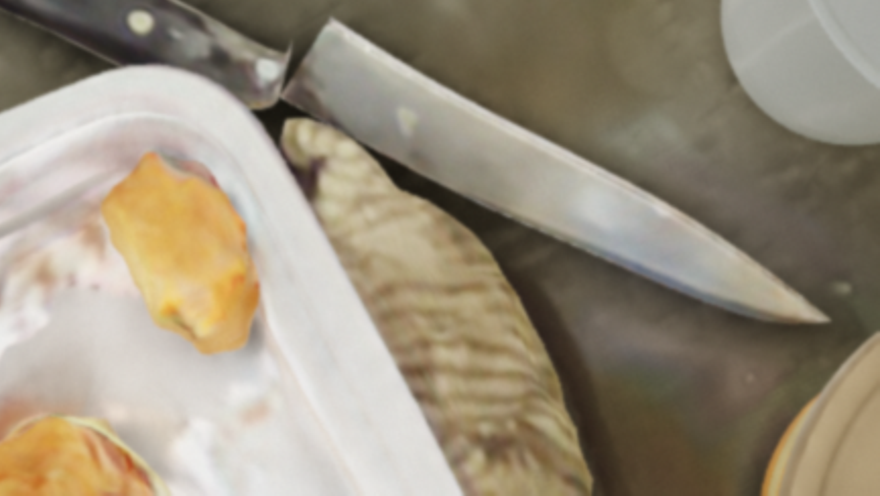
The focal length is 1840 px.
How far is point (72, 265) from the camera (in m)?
0.537
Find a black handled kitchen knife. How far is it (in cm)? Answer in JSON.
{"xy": [452, 155], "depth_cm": 54.0}
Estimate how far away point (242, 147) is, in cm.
50.4
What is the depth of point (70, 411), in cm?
53.3
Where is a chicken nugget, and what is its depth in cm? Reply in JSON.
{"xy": [183, 275], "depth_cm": 50.2}
